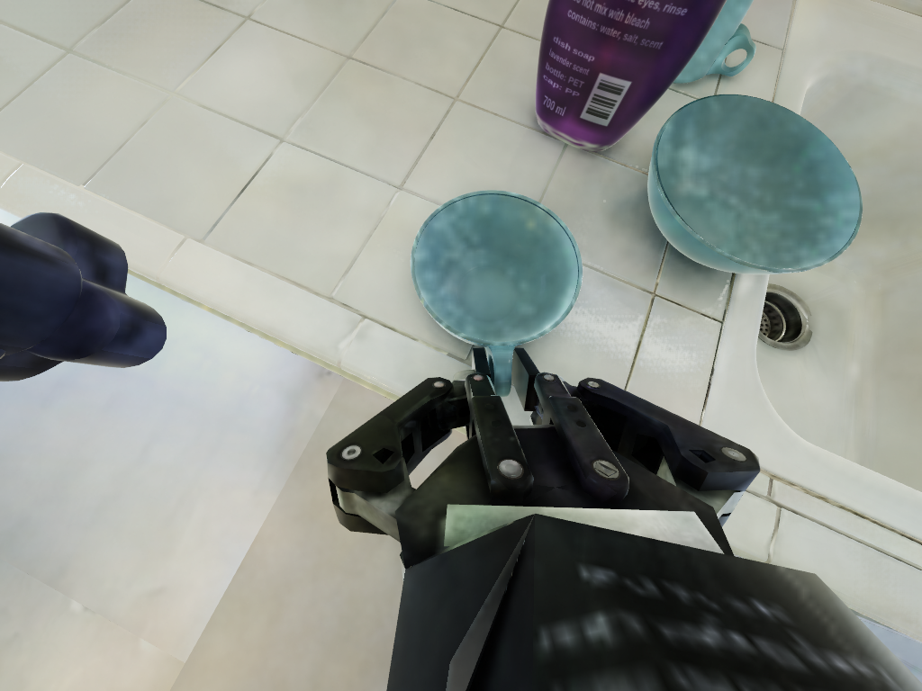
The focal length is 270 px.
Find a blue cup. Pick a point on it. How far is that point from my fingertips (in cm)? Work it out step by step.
Where the fingertips would meet: pixel (499, 363), depth ≈ 17.1 cm
Blue cup: pixel (489, 271), depth ≈ 20.6 cm
Forward = object depth − fingertip depth = 20.6 − 17.1 = 3.5 cm
Right of the fingertips ≈ -0.2 cm
Down from the fingertips ≈ -6.8 cm
Distance = √(forward² + right² + down²) = √(3.5² + (-0.2)² + (-6.8)²) = 7.7 cm
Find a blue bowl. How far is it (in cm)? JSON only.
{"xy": [735, 192], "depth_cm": 22.8}
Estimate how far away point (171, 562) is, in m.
0.921
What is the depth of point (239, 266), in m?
0.205
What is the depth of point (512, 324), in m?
0.193
